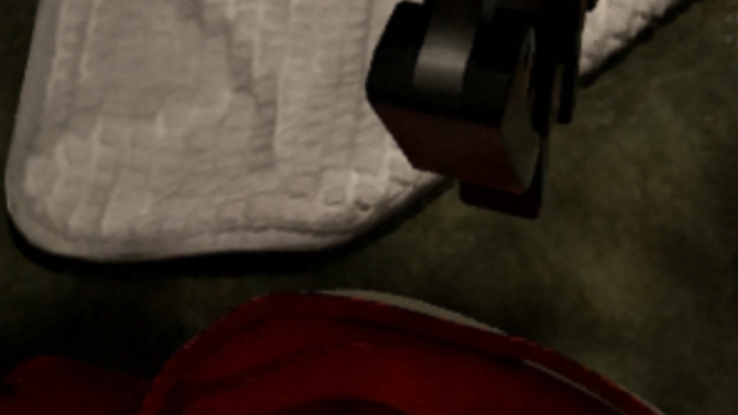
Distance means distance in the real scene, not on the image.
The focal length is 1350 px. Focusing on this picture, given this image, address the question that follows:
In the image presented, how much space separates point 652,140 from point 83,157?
245mm

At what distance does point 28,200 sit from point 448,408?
23.9cm

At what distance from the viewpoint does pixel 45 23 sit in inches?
25.11

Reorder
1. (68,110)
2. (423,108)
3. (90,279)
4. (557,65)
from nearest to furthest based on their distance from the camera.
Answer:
(423,108)
(557,65)
(90,279)
(68,110)

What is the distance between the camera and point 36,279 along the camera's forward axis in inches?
22.34

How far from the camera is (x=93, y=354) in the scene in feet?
1.784

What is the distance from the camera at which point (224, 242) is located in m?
0.545

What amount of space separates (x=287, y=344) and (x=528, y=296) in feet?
0.452

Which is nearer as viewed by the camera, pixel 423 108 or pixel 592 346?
pixel 423 108

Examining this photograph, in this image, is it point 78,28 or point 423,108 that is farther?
point 78,28

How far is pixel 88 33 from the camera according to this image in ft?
2.104

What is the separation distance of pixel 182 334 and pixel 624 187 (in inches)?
7.58

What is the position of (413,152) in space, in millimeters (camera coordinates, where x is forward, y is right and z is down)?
(287, 9, -12)

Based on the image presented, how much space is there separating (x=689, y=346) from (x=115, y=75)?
283 millimetres

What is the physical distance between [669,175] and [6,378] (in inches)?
11.25

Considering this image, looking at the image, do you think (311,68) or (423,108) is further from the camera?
(311,68)

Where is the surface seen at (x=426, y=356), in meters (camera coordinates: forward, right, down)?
(0.431, 0.018, 0.047)

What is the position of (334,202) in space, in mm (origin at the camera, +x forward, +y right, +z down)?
(545, -14, -2)

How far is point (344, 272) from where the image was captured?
0.555m

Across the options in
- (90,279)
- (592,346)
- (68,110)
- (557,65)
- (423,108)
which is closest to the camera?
(423,108)

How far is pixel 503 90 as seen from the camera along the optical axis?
0.247m

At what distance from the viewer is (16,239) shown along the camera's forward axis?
58.0 centimetres

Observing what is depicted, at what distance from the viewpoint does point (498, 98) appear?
0.809 feet
